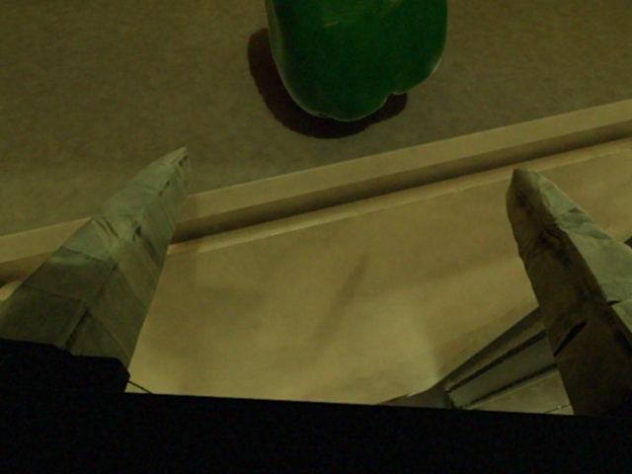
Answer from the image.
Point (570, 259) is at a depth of 0.090 m.
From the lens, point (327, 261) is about 0.265 m away.
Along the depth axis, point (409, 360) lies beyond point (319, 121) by 0.472 m.
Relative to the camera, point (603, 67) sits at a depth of 0.220 m.
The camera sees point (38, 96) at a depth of 0.205 m.
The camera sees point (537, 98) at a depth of 0.207 m.
